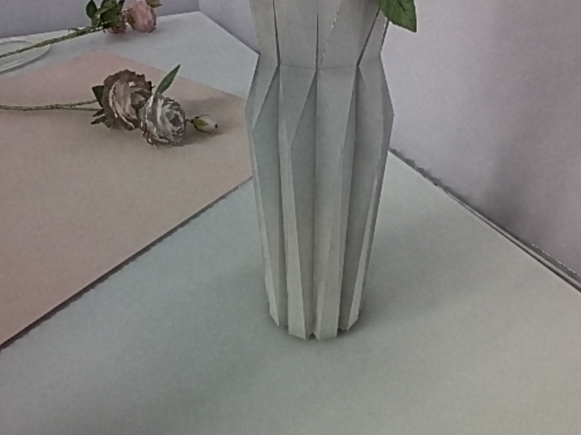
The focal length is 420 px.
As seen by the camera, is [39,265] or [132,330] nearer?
[132,330]

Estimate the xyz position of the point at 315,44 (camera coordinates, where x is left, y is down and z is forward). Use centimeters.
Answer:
(-1.1, -7.5, 18.8)

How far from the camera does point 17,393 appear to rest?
0.295 metres

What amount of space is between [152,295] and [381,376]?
0.198 m

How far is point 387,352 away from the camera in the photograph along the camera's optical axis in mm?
311

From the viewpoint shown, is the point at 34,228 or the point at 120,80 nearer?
the point at 34,228

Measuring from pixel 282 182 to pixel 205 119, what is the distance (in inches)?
13.99

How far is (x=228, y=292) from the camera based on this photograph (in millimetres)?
361

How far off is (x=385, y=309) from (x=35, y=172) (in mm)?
430

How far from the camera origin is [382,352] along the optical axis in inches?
12.27

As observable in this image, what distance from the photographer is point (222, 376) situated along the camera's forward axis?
300 millimetres

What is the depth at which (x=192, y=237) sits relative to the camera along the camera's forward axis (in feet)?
1.364

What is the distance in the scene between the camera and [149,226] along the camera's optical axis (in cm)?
42.5

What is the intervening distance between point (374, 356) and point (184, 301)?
6.33 inches

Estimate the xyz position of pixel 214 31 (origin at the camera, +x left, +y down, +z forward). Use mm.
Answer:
(160, -393, 918)

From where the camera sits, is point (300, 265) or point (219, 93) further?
point (219, 93)

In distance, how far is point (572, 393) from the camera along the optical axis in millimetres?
282
